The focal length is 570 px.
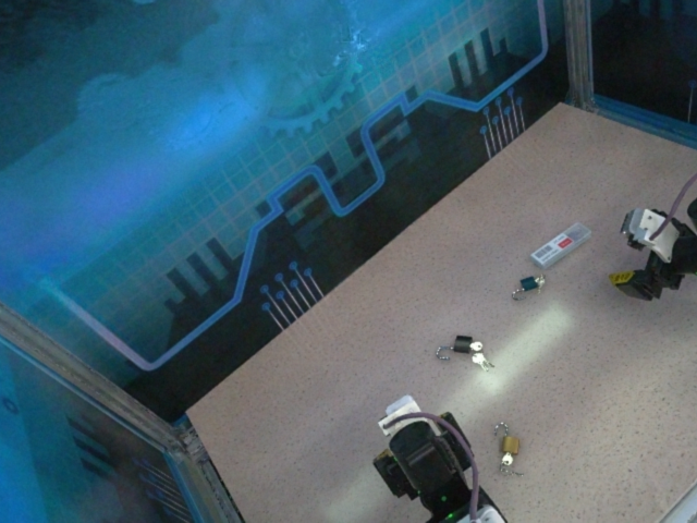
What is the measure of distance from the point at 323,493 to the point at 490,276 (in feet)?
1.652

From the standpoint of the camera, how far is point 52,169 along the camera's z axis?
31.56 inches

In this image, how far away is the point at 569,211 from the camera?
114.7cm

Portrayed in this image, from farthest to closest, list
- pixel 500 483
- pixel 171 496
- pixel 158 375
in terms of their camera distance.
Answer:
pixel 158 375 → pixel 171 496 → pixel 500 483

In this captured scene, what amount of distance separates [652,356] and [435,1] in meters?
0.709

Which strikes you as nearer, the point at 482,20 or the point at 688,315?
the point at 688,315

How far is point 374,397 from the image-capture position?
1.032 m

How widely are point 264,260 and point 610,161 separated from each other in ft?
2.430

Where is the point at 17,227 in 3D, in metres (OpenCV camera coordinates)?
(-0.472, -0.049, 0.811)

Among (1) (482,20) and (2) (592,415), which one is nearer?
(2) (592,415)

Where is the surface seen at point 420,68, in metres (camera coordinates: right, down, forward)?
(0.137, -0.367, 1.087)

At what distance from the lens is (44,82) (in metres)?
0.746

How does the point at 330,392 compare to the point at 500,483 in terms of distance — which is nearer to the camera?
the point at 500,483

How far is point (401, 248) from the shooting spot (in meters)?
1.239

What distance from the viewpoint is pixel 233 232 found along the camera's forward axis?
1.024m

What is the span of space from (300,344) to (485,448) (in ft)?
1.402

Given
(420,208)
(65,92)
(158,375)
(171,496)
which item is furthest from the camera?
(420,208)

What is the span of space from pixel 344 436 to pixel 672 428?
509 millimetres

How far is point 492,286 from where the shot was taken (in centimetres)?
109.7

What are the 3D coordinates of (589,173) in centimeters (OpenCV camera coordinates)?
(50.0, -18.2, 119.2)

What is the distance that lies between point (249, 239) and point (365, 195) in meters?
0.260

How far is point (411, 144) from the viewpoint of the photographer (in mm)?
1165

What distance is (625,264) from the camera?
102.9cm
